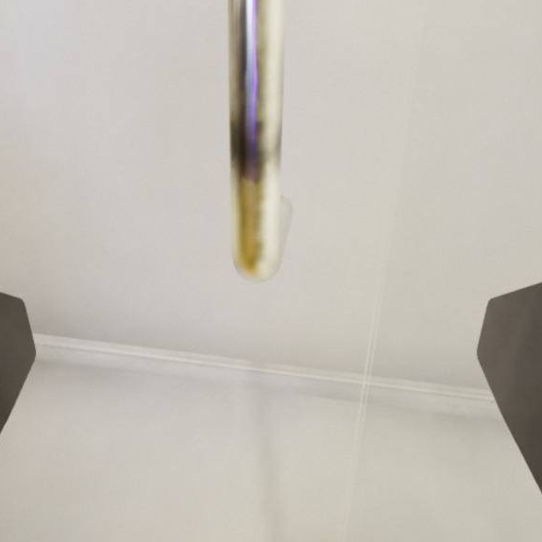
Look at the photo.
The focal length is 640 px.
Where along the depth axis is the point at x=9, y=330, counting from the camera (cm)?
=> From the lens, the point at x=9, y=330 is about 9.5 centimeters away.
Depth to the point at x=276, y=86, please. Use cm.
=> The point at x=276, y=86 has a depth from the camera of 21.4 centimeters.
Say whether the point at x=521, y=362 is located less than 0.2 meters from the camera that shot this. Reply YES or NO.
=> YES.
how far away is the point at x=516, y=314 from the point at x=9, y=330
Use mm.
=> The vector from the point at x=9, y=330 to the point at x=516, y=314 has a length of 73 millimeters.
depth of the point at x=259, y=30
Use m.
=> From the viewpoint of this photo, the point at x=259, y=30 is 0.201 meters away.
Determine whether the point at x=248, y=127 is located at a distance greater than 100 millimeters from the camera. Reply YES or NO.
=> YES.
